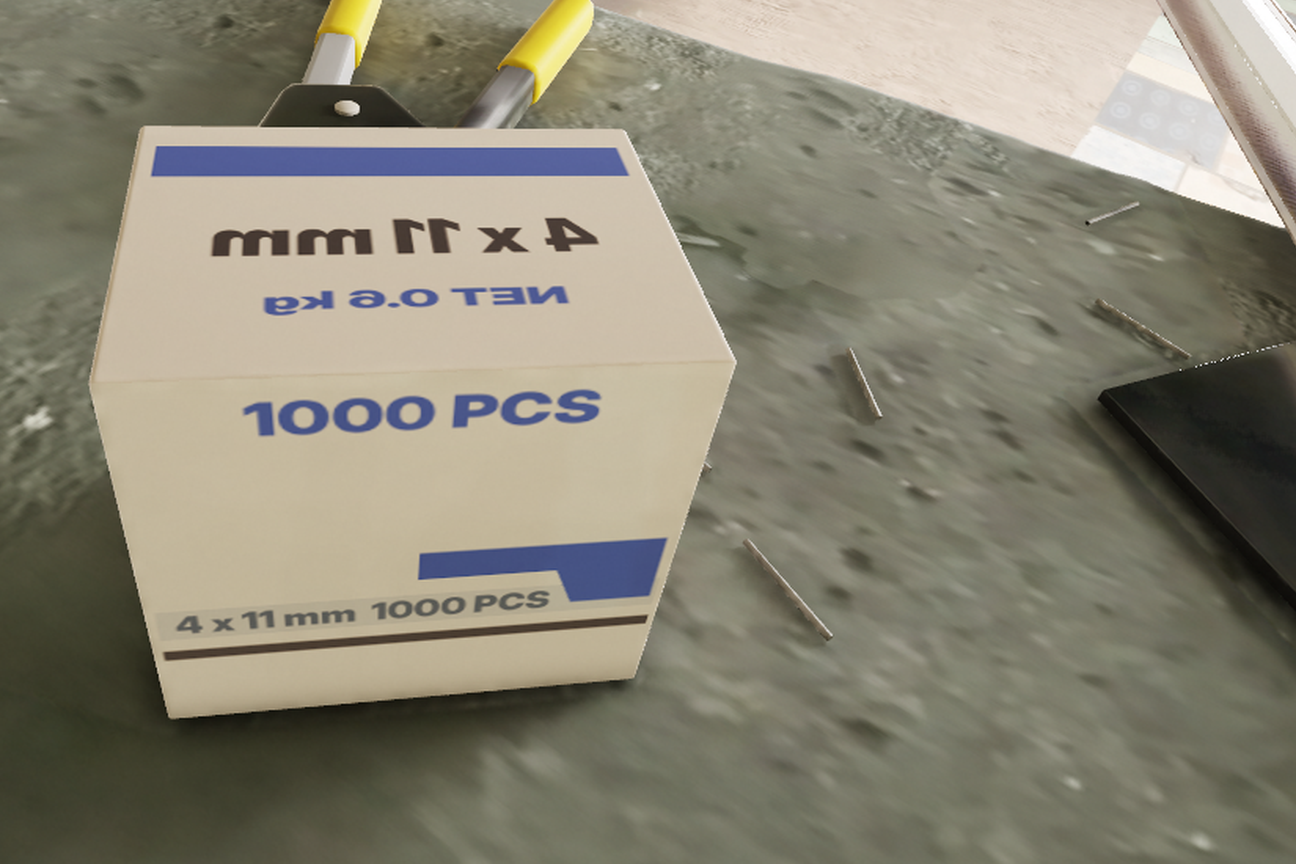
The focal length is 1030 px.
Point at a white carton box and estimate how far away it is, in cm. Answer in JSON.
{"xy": [497, 352], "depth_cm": 18.7}
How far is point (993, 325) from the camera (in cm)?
39.3
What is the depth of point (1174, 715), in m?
0.271
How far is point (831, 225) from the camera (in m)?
0.436
